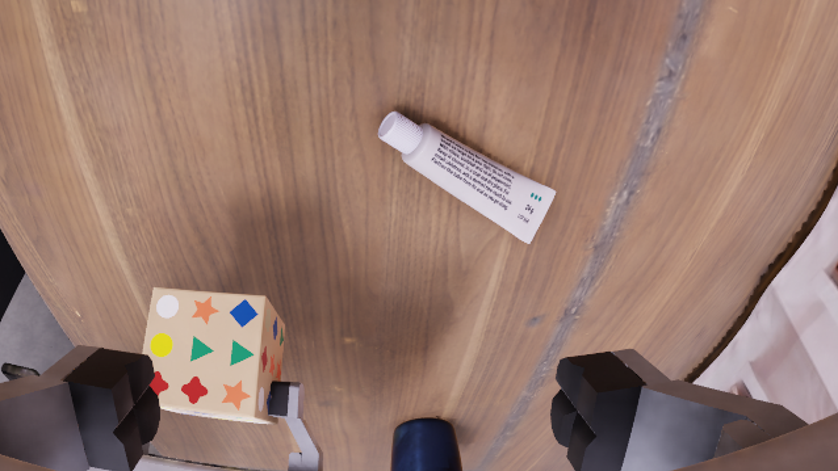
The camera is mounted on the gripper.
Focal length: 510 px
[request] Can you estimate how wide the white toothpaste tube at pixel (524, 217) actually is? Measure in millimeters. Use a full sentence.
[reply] The white toothpaste tube at pixel (524, 217) is approximately 28 millimetres in width.
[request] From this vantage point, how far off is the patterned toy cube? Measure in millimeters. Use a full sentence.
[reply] The depth of the patterned toy cube is 212 millimetres.
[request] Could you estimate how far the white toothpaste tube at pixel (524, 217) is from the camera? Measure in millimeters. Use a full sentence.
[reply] Looking through the camera, the white toothpaste tube at pixel (524, 217) is about 301 millimetres away.
